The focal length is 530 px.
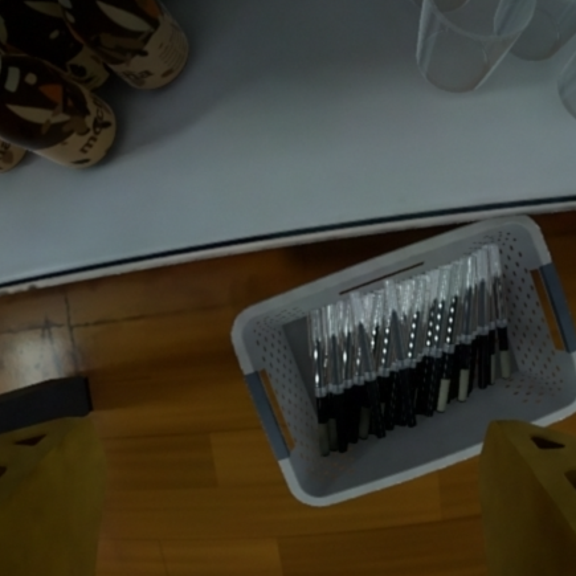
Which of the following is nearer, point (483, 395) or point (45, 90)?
point (45, 90)

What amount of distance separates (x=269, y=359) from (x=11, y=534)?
1.244 feet

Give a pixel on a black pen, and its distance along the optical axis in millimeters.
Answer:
(466, 288), 445 millimeters

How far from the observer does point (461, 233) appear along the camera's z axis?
37.2 cm

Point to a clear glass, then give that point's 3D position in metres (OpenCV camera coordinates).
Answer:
(454, 23), at (0.119, -0.195, 0.339)

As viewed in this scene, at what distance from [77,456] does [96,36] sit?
280 millimetres

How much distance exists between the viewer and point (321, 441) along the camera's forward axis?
46.5 cm

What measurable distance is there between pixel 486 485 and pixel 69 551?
0.235ft

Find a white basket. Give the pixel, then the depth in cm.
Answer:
(415, 450), 40.3 cm

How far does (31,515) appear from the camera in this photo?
6.3 cm

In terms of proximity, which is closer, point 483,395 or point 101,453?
point 101,453

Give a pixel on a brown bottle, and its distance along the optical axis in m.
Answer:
[123,35], 0.287 m

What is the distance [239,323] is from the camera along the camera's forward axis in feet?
1.288

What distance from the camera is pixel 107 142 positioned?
36.8cm

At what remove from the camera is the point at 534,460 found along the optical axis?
0.217 ft

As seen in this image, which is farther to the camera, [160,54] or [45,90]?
[160,54]

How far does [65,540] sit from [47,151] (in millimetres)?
313

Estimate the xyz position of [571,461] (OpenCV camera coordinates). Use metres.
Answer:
(0.040, 0.024, 0.064)

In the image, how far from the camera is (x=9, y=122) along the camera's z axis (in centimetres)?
27.4

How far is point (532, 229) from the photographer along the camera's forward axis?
1.197ft

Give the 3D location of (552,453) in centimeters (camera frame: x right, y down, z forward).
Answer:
(3.8, 2.4, 6.8)
